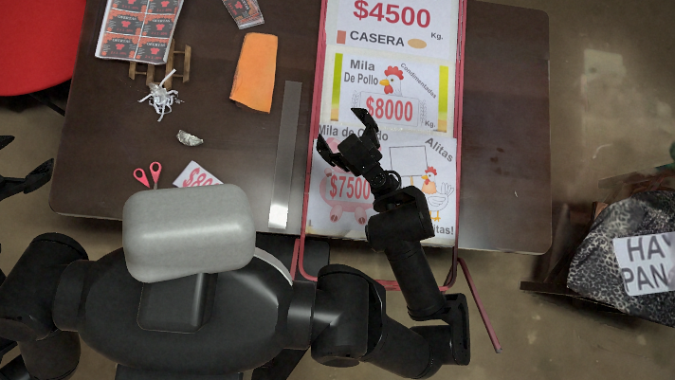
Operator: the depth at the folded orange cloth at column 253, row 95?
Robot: 1.28 m.
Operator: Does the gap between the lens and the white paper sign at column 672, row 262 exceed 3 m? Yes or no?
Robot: No.
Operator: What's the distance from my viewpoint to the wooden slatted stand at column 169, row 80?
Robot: 1.26 m.
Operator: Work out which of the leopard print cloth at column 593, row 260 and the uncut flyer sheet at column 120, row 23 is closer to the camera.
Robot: The uncut flyer sheet.
